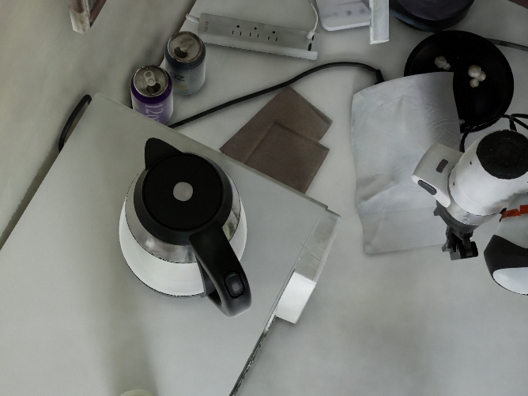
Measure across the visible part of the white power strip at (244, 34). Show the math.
Actual size ≈ 20.4 cm
Opposite edges: (197, 26), (318, 47)
Apparent size = sqrt((318 - 197)^2 + (47 - 26)^2) = 123 px
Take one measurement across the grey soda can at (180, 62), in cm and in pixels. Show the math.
Actual size ≈ 6.5 cm
Opposite edges: (164, 62), (205, 62)
Apparent size = 205 - 164 = 41 px
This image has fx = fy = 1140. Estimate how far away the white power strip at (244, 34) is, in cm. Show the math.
Distance from the camera = focal length * actual size / apparent size = 1140 * 20.4 / 123 = 189.1 cm
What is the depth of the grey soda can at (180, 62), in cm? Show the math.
Distance from the camera = focal length * actual size / apparent size = 1140 * 6.5 / 41 = 180.7 cm
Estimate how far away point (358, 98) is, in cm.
188.6
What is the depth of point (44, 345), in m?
1.458
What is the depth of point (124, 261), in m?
1.493
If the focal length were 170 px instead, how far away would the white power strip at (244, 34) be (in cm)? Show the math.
Distance from the camera = focal length * actual size / apparent size = 170 * 20.4 / 123 = 28.2 cm
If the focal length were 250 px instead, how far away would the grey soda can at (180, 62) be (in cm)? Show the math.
Distance from the camera = focal length * actual size / apparent size = 250 * 6.5 / 41 = 39.6 cm
